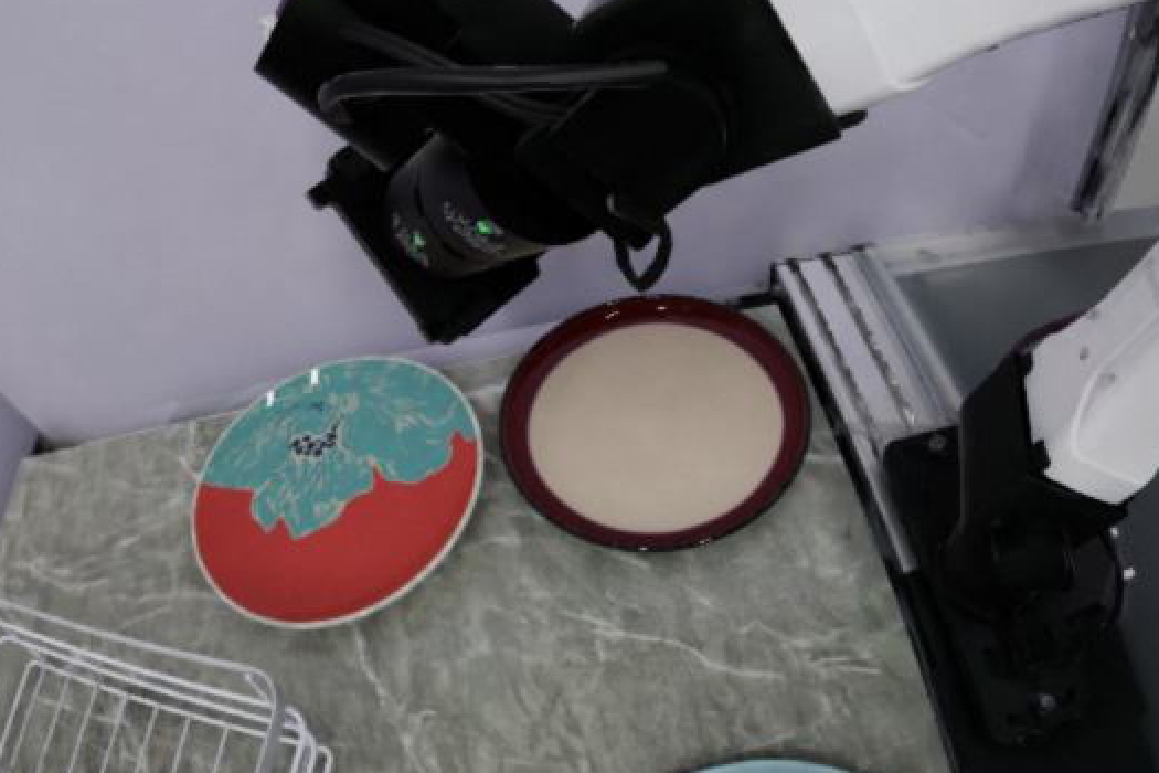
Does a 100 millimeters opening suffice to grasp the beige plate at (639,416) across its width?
Nope
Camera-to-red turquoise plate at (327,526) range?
459 millimeters
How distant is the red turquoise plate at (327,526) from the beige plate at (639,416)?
222 millimeters
